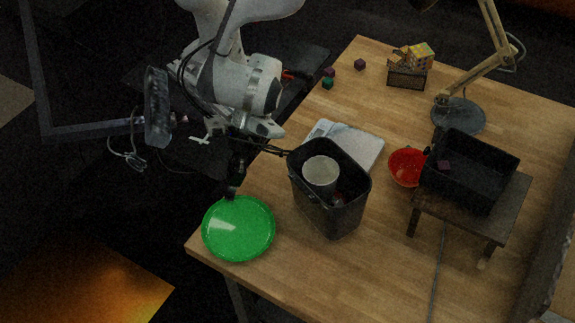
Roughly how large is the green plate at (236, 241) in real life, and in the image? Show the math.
Physical size ~ 17.6 cm
Edge pixels: (201, 228), (275, 228)
Size in pixels = 275 - 201 = 74 px
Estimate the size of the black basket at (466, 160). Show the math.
Physical size ~ 18.7 cm
Edge pixels: (425, 148), (504, 189)
Size in pixels = sqrt((504 - 425)**2 + (189 - 148)**2) = 89 px
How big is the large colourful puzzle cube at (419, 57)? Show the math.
Physical size ~ 8.5 cm
Edge pixels: (406, 61), (434, 53)
Size in pixels = sqrt((434 - 406)**2 + (61 - 53)**2) = 29 px
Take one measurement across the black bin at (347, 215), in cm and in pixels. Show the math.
Physical size ~ 23.0 cm
Edge pixels: (296, 148), (360, 223)
Size in pixels = sqrt((360 - 296)**2 + (223 - 148)**2) = 99 px
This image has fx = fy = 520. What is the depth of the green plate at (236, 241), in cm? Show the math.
Depth = focal length * physical size / size in pixels = 520 * 17.6 / 74 = 123.7 cm
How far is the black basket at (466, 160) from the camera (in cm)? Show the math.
Depth = focal length * physical size / size in pixels = 520 * 18.7 / 89 = 109.3 cm
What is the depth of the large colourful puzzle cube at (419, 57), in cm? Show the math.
Depth = focal length * physical size / size in pixels = 520 * 8.5 / 29 = 152.4 cm
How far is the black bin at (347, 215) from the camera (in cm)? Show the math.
Depth = focal length * physical size / size in pixels = 520 * 23.0 / 99 = 120.8 cm
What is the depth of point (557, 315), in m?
1.100
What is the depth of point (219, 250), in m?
1.216
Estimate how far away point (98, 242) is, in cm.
209.0
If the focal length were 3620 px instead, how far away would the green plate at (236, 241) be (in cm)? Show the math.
Depth = focal length * physical size / size in pixels = 3620 * 17.6 / 74 = 861.0 cm
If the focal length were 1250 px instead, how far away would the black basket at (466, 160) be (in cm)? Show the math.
Depth = focal length * physical size / size in pixels = 1250 * 18.7 / 89 = 262.6 cm
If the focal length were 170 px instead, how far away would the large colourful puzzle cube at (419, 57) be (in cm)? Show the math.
Depth = focal length * physical size / size in pixels = 170 * 8.5 / 29 = 49.8 cm
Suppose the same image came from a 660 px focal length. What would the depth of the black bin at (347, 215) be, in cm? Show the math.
Depth = focal length * physical size / size in pixels = 660 * 23.0 / 99 = 153.3 cm
